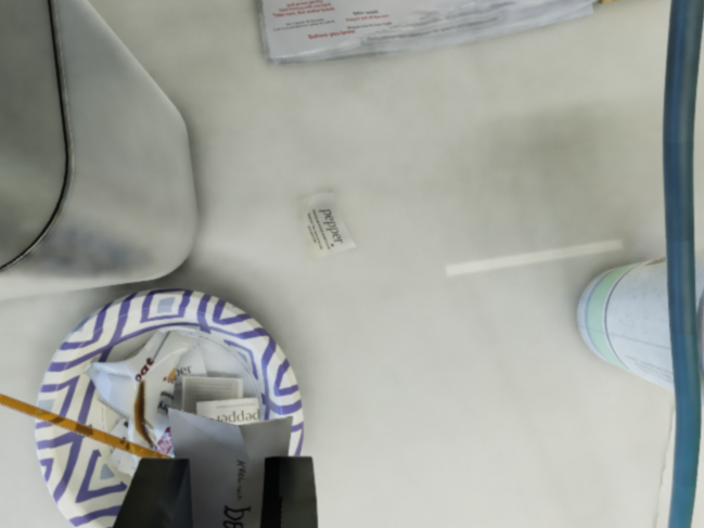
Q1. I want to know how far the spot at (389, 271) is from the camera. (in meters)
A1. 0.314 meters

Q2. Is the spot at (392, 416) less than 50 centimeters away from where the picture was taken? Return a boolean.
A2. True

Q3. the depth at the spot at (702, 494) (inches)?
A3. 12.7 inches

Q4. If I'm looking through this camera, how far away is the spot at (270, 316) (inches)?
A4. 12.1 inches

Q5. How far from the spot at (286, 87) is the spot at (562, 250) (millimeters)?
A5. 197 millimeters

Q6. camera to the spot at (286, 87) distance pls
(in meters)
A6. 0.312 meters

